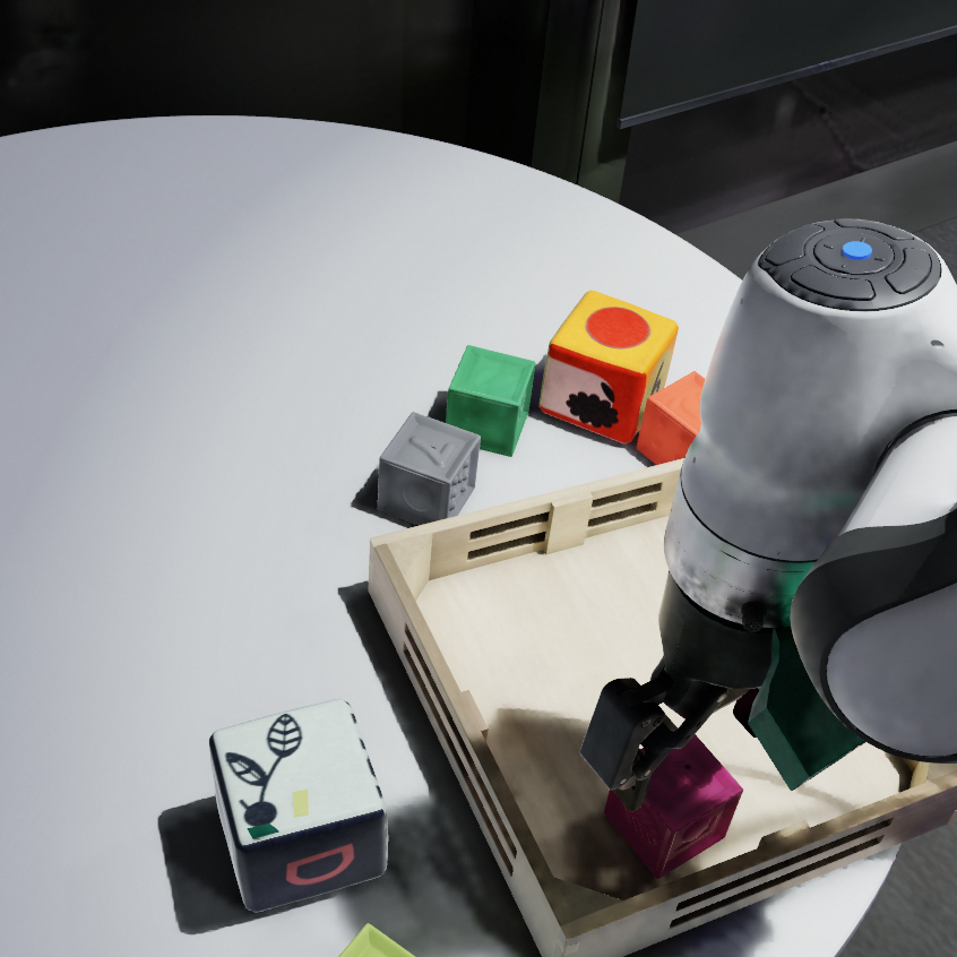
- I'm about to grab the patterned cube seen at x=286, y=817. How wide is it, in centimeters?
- ~8.4 cm
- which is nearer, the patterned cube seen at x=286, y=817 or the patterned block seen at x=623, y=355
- the patterned cube
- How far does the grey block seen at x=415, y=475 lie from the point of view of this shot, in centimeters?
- ~95.3 cm
